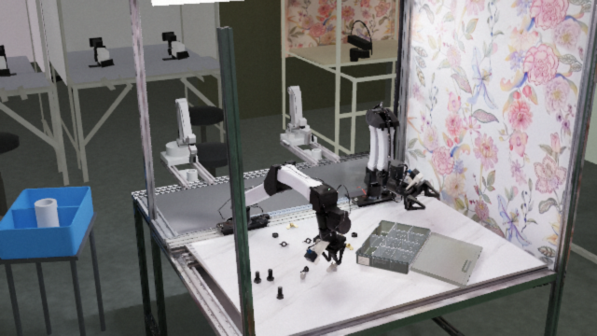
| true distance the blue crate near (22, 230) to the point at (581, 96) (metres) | 2.13 |
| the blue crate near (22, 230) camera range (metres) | 2.70 |
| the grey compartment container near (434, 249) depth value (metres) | 2.47 |
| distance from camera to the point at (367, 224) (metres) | 2.72 |
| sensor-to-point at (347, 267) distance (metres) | 2.40 |
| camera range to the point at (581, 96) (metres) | 2.19 |
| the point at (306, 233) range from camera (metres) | 2.65 |
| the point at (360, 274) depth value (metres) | 2.35 |
